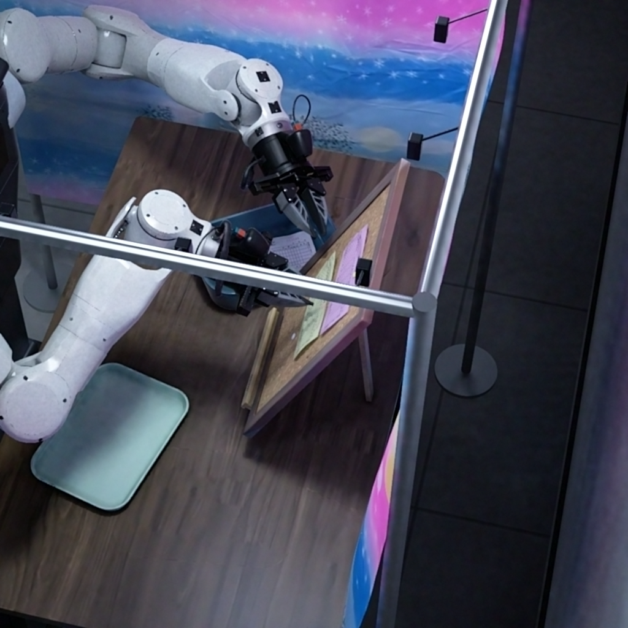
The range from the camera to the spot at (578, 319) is 12 ft.
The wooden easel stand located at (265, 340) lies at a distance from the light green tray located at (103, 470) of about 1 ft.
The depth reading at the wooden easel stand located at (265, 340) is 8 ft.
